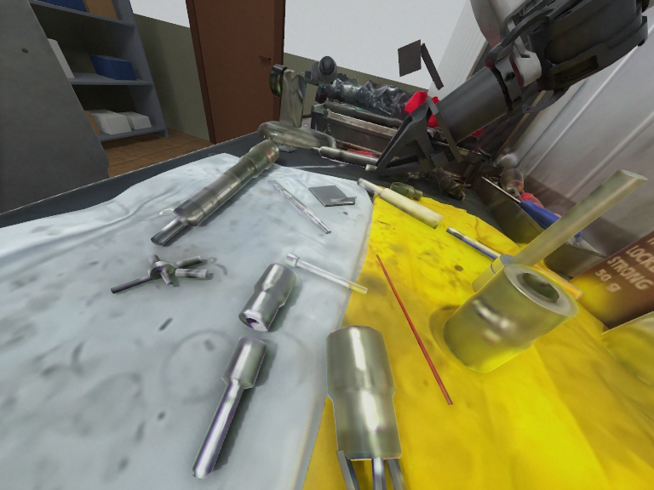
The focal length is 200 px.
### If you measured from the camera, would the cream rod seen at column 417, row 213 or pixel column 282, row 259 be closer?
Pixel column 282, row 259.

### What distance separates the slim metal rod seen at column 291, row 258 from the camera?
14.2 cm.

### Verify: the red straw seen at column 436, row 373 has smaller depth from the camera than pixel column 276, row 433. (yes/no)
No.

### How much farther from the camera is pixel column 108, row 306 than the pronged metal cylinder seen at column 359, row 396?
2.8 cm.

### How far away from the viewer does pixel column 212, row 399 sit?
8.4 cm.

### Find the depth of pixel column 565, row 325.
15.6 cm.

